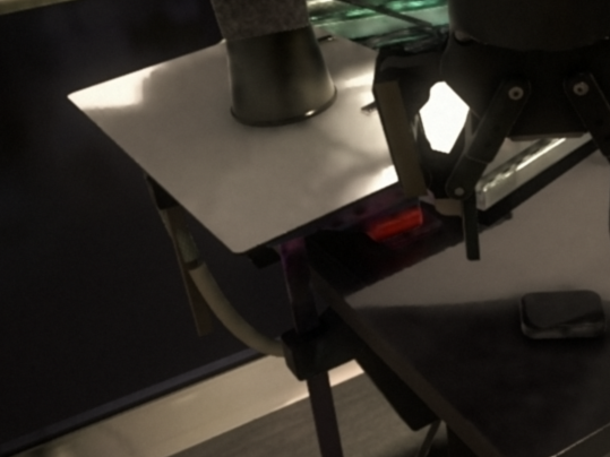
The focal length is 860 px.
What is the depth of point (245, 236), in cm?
43.9
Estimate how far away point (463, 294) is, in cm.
46.9
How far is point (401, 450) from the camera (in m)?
1.683
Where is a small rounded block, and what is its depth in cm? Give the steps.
Position in the image: (567, 316)
Edges: (520, 315), (604, 312)
Size in pixels = sqrt((604 - 520)^2 + (315 - 312)^2) = 84 px
Real size: about 4.2 cm
Distance from the camera = focal length * real size / size in pixels = 860 * 4.2 / 84 = 43.0 cm
